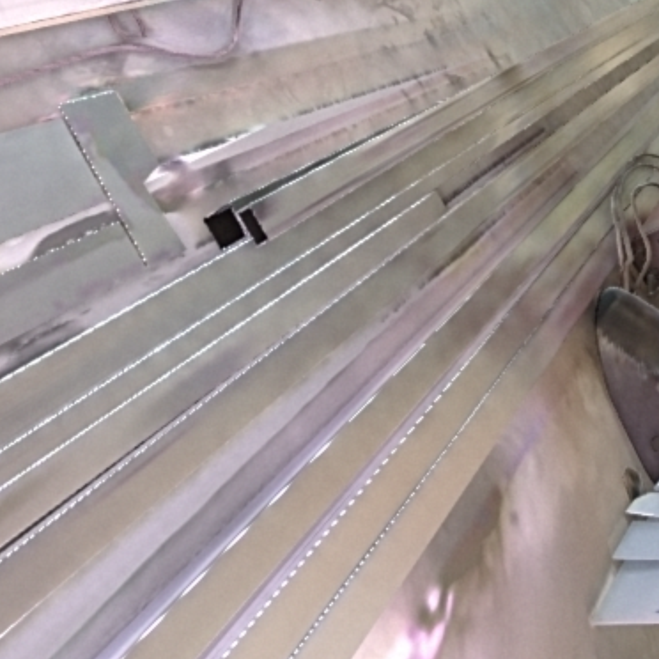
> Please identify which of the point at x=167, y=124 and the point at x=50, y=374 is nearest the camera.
The point at x=50, y=374
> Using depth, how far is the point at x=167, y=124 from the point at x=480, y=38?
1.1 m
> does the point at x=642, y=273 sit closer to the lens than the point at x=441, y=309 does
Nope
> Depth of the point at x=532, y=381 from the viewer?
1.5 m
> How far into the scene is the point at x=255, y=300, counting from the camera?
1.1 m
